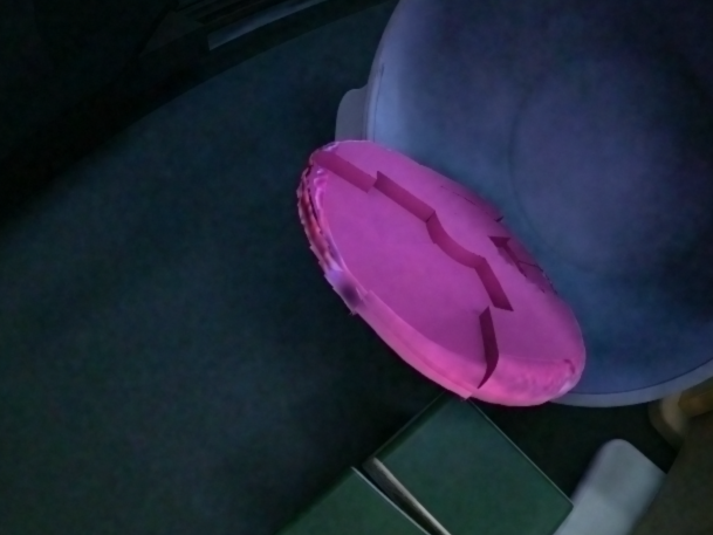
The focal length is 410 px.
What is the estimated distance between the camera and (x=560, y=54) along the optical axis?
0.12m

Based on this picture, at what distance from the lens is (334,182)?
86mm

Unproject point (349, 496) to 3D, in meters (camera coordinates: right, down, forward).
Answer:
(-0.001, 0.040, 0.063)

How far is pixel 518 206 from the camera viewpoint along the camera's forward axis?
138 mm

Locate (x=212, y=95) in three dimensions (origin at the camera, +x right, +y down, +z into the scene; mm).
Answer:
(-65, -78, 166)

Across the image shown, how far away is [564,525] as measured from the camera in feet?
0.28

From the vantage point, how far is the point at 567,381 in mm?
70

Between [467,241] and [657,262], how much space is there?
0.07 m

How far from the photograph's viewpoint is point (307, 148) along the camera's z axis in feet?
0.50

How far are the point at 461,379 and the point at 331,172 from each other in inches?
2.11

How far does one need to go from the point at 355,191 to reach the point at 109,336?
88mm

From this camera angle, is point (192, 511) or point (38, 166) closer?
point (192, 511)

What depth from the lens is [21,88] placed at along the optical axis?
11.8 centimetres

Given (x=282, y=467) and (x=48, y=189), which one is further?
(x=48, y=189)

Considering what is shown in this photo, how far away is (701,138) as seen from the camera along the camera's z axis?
0.09 metres

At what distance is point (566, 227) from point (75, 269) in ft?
0.55

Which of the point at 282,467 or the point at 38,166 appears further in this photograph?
the point at 38,166
